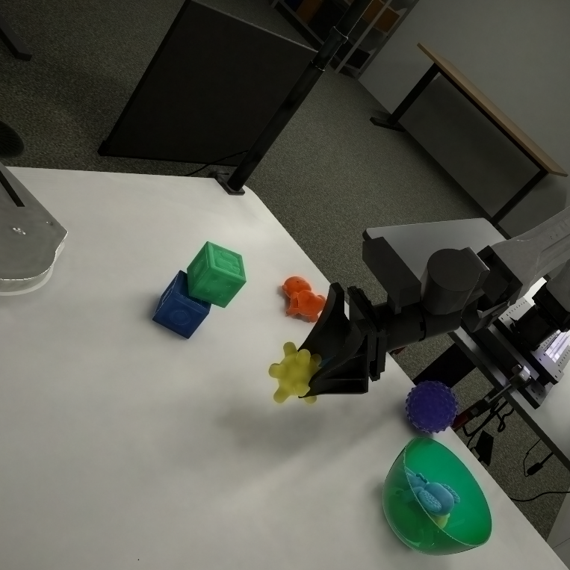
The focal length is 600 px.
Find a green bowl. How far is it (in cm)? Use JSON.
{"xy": [419, 536], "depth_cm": 72.5}
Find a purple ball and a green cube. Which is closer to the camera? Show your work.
Purple ball: pixel (420, 403), depth: about 94.5 cm
Green cube: pixel (222, 272), depth: about 74.4 cm
Comparison: 74.4 < 94.5
Answer: green cube
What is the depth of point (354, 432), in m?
0.873
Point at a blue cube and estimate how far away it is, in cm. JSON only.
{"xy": [180, 315], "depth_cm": 76.6}
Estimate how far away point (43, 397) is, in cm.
59.3
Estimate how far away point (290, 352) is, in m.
0.699
